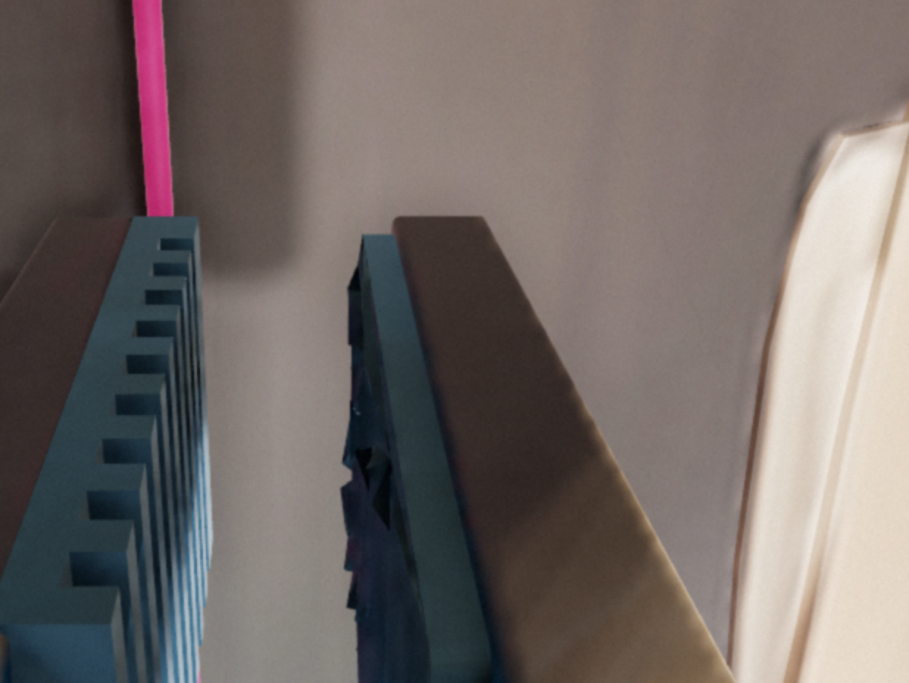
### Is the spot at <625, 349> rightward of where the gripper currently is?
Yes

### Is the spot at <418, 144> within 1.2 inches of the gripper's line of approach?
Yes

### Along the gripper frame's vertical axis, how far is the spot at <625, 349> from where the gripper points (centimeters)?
Down: 1.8 centimeters

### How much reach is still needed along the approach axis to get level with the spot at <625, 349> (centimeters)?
4.5 centimeters

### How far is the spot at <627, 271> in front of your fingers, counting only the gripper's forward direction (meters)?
0.044 meters

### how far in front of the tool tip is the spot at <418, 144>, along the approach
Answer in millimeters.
30 millimeters

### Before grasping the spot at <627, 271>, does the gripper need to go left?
No

